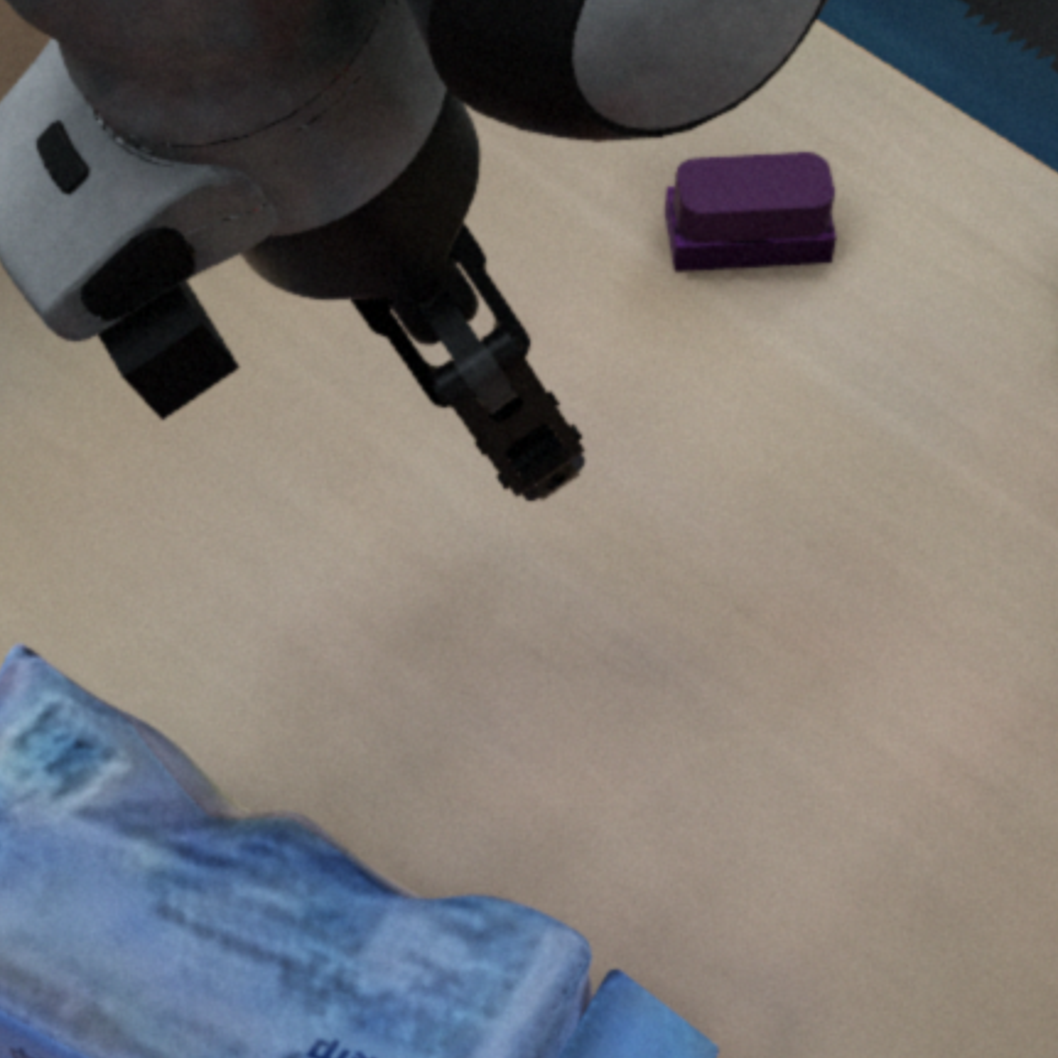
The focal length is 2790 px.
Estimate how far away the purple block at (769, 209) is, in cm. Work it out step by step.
True size ≈ 6.5 cm
Edge pixels: (665, 216), (831, 206)
Apparent size = √((831 − 665)² + (216 − 206)²) = 166 px
Distance from the camera = focal length × true size / apparent size = 2790 × 6.5 / 166 = 109.2 cm
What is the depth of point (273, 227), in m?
0.71
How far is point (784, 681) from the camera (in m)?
0.98
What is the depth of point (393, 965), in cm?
83.7
